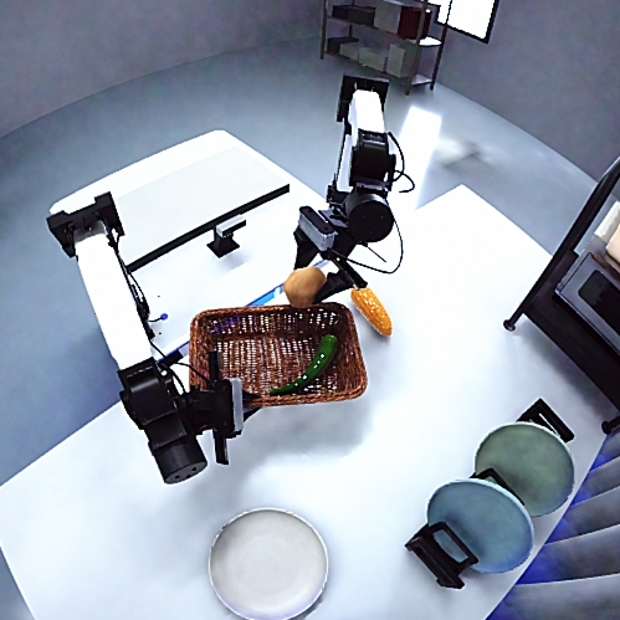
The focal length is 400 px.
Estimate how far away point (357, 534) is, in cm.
62.8
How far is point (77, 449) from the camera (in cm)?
69.6
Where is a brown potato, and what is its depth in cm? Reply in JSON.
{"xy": [305, 285], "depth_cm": 63.8}
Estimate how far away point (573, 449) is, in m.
0.69
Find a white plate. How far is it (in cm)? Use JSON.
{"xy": [282, 582], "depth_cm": 58.3}
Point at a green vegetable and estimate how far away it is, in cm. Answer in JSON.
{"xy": [323, 352], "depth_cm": 68.2}
